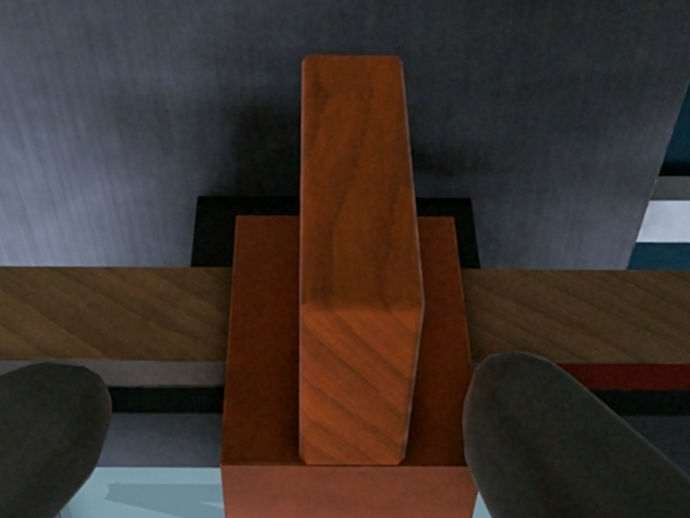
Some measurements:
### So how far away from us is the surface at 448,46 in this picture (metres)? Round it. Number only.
0.18

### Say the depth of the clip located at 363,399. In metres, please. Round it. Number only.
0.12

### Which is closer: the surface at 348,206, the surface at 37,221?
surface at 348,206

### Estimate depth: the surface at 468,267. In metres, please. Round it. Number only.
0.20

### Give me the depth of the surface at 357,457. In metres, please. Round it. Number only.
0.12

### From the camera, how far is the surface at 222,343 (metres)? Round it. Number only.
0.14

